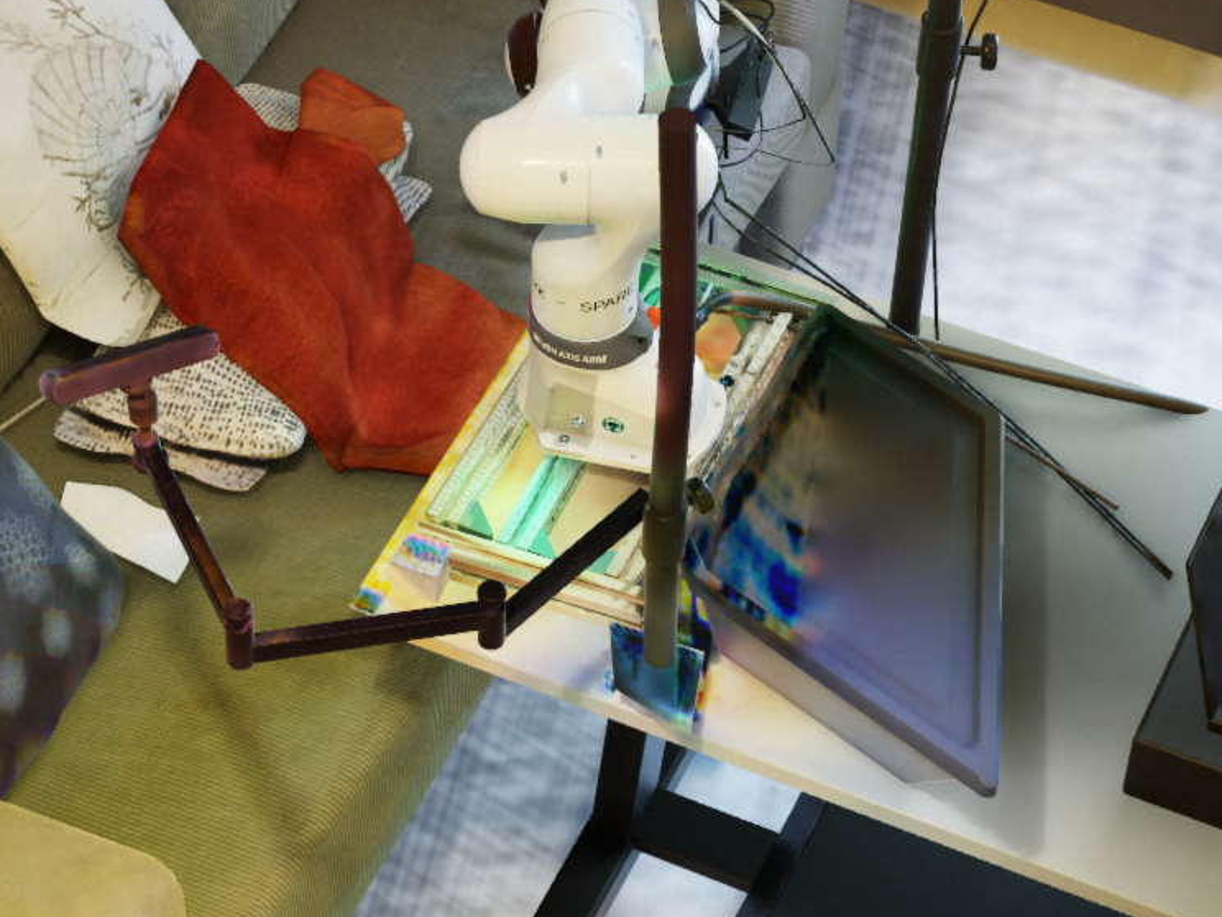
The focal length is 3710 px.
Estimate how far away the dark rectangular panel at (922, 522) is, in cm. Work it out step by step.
Actual span ≈ 36.6 cm
Opposite edges: (802, 711), (995, 409)
Span in the image = sqrt((995 - 802)^2 + (711 - 409)^2) = 358 px
Depth = focal length * actual span / span in the image = 3710 * 36.6 / 358 = 379.3 cm
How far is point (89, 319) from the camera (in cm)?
431.0
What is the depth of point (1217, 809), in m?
3.602
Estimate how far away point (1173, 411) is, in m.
3.982
